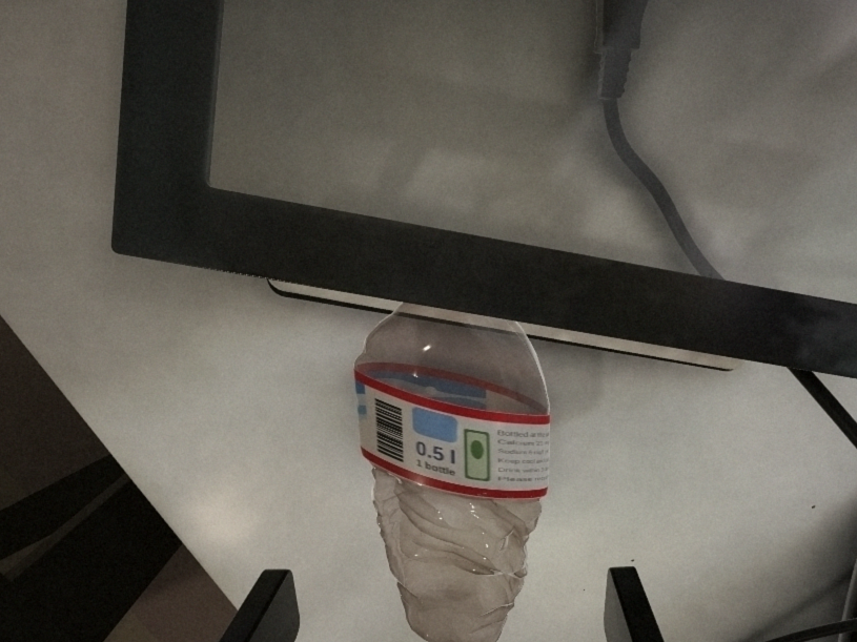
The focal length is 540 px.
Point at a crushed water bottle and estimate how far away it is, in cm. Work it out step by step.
Position in the image: (456, 546)
Edges: (372, 483), (548, 469)
Size in the image = √((548 − 372)² + (483 − 469)²) = 177 px
True size ≈ 7.4 cm
Depth = focal length × true size / size in the image = 540 × 7.4 / 177 = 22.6 cm
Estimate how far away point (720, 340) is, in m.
0.190
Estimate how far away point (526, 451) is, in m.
0.220
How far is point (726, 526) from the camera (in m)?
0.284
